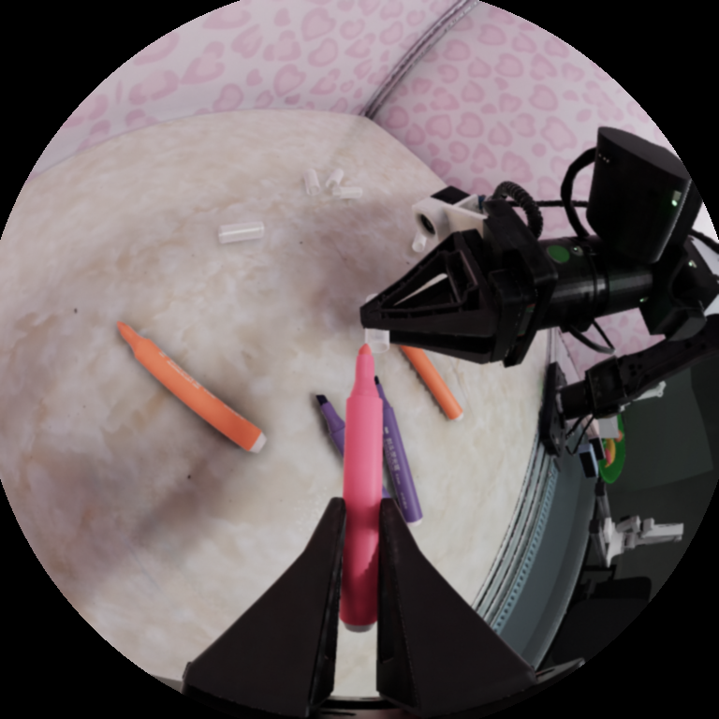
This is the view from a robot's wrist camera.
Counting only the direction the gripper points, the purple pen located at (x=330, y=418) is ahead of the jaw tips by 81 millimetres.
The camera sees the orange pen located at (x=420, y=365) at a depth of 227 millimetres.
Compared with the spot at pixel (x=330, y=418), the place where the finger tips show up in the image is lower.
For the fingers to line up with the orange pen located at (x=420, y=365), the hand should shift 52 millimetres to the right.
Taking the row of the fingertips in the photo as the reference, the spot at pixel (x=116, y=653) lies below it.
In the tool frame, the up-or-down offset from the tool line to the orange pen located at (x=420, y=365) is 1 millimetre up.
